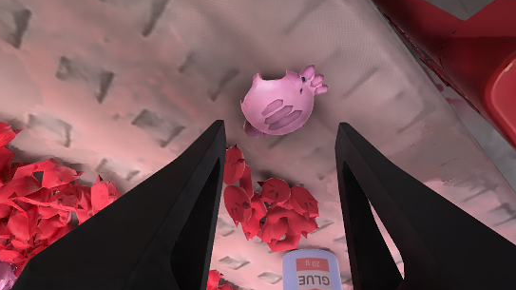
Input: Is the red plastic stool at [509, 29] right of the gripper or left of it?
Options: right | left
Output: right
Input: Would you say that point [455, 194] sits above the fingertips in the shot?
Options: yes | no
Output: no
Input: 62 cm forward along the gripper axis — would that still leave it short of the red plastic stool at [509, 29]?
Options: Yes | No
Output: No
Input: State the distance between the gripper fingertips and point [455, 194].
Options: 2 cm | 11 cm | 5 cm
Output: 11 cm
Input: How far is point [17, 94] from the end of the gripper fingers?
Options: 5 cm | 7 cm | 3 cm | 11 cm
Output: 11 cm
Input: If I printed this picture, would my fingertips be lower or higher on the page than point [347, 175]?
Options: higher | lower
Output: higher
